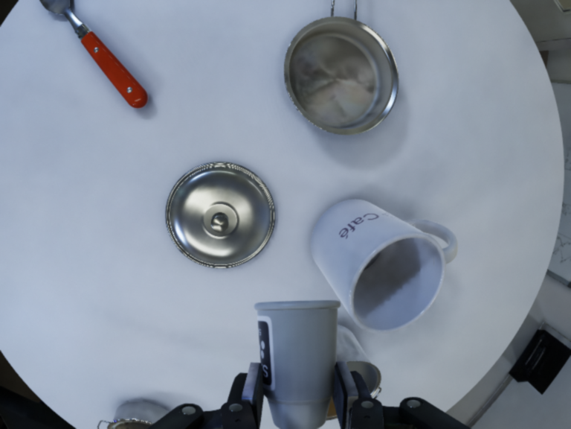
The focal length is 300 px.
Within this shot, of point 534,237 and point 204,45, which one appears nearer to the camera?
point 204,45

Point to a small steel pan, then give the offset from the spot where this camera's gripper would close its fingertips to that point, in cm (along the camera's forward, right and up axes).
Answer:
[339,61], offset (8.8, 4.0, 22.1)

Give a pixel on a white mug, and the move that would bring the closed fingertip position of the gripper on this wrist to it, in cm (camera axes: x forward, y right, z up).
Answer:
[382,252], offset (14.2, 9.1, 4.9)

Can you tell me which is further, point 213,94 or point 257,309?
point 213,94

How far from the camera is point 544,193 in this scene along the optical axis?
33.7cm

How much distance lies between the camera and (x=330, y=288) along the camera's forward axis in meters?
0.296

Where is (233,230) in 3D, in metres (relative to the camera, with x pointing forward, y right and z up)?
(0.248, -0.044, -0.014)

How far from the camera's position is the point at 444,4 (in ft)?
0.759

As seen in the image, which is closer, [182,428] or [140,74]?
[182,428]

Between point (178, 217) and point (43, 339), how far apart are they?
0.816 feet

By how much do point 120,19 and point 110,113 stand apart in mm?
84

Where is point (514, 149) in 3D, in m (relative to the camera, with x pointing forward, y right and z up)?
(0.299, 0.299, 0.085)

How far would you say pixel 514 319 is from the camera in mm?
407

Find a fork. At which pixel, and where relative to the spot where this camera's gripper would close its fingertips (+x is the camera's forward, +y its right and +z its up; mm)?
(114, 70), offset (44, -143, 201)

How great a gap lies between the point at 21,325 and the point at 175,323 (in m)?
0.211

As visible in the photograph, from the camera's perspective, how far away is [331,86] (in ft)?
0.780

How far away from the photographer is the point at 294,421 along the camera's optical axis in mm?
120

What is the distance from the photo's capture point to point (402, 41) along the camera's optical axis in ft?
0.777

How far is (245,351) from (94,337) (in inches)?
6.80

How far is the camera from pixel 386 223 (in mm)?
202
